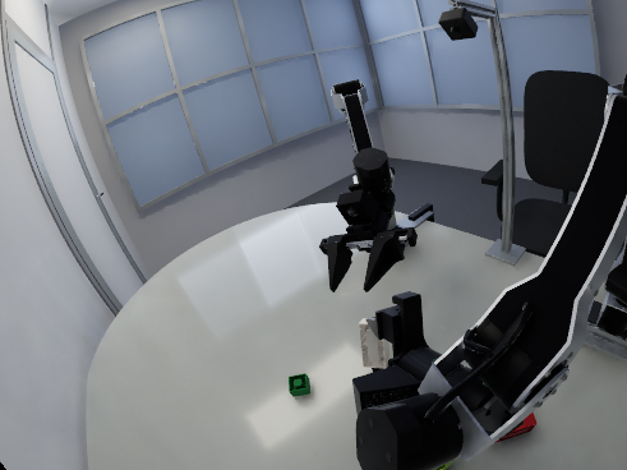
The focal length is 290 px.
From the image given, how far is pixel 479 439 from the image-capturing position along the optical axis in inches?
4.71

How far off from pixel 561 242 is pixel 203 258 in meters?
1.03

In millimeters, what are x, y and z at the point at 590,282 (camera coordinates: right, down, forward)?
(152, 29, 105)

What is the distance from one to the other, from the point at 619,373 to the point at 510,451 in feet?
0.75

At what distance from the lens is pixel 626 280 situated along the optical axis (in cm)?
20.3

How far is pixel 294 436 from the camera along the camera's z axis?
0.37 meters

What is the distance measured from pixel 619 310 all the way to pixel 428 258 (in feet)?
1.46

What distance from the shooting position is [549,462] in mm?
194

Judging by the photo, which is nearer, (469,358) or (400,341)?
(469,358)

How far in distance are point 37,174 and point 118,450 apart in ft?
3.60

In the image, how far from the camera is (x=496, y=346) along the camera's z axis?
0.14 metres

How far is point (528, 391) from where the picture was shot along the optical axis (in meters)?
0.11

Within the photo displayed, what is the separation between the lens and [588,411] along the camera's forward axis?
215 millimetres

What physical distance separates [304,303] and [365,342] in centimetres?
30.8

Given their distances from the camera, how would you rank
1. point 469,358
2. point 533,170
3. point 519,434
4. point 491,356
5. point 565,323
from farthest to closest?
point 533,170, point 519,434, point 469,358, point 491,356, point 565,323

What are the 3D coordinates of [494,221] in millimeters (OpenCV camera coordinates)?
(1345, -96, 1845)

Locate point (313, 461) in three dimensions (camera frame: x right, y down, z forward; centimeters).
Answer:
(-1.1, 32.9, 32.9)

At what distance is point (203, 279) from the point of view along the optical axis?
870mm

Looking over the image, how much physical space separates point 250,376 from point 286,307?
0.19m

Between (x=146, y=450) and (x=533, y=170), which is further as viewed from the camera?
(x=533, y=170)

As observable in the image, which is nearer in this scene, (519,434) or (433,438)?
(433,438)

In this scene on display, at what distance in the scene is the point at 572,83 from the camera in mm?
739

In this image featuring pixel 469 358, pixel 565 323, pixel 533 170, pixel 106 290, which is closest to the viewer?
pixel 565 323
